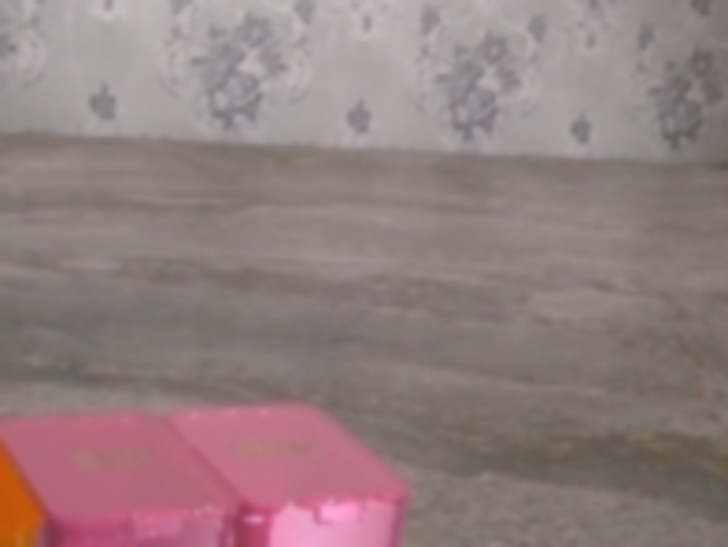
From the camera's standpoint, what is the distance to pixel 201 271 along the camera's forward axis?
430 mm

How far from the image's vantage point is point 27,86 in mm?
601

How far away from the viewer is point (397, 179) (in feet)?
1.982

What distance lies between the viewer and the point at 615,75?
0.713 metres

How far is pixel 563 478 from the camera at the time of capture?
30.9 cm

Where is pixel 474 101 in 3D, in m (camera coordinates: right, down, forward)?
(0.050, -0.078, 0.686)

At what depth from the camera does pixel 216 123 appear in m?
0.638

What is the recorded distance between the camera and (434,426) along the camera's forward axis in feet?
1.080

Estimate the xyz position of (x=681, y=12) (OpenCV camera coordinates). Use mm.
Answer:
(152, -124, 719)

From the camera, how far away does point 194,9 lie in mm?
620

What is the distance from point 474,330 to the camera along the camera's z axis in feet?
1.330

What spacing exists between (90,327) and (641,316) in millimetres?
164

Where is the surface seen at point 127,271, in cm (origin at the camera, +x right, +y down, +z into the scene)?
(-6.6, -0.1, 42.0)
